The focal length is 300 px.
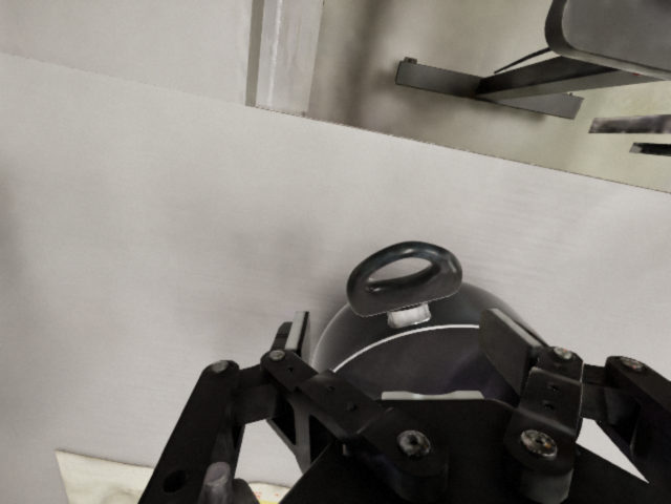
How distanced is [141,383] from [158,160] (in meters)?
0.29

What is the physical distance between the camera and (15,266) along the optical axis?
0.33 meters

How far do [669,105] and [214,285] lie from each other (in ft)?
5.22

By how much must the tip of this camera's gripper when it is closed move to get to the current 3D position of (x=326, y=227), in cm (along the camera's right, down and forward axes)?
(-3.9, -5.9, 13.9)

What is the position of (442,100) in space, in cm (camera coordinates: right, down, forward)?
(37.8, -53.4, 107.2)

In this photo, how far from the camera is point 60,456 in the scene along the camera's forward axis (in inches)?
17.81

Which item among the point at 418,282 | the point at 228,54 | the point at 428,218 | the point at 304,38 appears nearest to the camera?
the point at 418,282

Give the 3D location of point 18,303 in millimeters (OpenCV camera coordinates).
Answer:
(-363, 59, 348)

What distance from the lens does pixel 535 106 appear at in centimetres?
98.1

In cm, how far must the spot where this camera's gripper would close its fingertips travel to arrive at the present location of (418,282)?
5.1

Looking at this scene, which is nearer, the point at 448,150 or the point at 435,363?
the point at 448,150

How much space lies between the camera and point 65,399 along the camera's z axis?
41.0 centimetres

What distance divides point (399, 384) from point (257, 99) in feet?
1.35

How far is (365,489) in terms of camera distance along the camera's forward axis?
0.06 meters

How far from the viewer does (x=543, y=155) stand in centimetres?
114.2

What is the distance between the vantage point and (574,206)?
29.1 centimetres

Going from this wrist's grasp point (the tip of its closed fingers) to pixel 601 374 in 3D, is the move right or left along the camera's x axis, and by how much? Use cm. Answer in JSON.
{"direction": "right", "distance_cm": 6.1}

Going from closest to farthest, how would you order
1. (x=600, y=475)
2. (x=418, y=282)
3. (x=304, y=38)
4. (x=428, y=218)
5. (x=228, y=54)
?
1. (x=600, y=475)
2. (x=418, y=282)
3. (x=228, y=54)
4. (x=428, y=218)
5. (x=304, y=38)

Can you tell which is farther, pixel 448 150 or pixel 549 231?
pixel 549 231

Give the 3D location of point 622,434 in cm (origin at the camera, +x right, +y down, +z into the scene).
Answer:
(9.1, 5.8, 9.7)

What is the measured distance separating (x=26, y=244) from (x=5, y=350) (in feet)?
0.55

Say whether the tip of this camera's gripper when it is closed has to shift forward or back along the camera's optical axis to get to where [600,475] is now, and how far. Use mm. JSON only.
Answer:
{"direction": "back", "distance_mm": 100}

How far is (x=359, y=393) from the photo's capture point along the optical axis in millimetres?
82

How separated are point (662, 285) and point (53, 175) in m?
0.62

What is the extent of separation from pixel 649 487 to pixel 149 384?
47.0cm

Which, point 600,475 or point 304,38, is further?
point 304,38

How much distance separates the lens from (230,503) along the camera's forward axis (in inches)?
2.62
